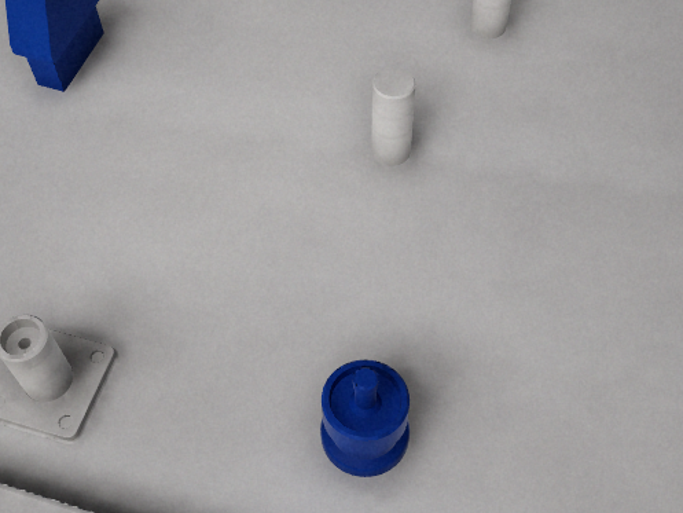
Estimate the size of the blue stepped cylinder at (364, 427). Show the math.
Real size ≈ 1.9 cm
Edges: (364, 359), (364, 477)
Apparent size = 477 - 359 = 118 px
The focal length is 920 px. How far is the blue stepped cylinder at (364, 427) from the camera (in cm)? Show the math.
Depth = focal length × real size / apparent size = 920 × 1.9 / 118 = 14.8 cm
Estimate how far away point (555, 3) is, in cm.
19.8
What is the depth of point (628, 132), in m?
0.179
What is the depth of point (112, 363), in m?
0.157
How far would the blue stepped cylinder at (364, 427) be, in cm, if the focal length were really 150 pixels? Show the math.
Depth = focal length × real size / apparent size = 150 × 1.9 / 118 = 2.4 cm
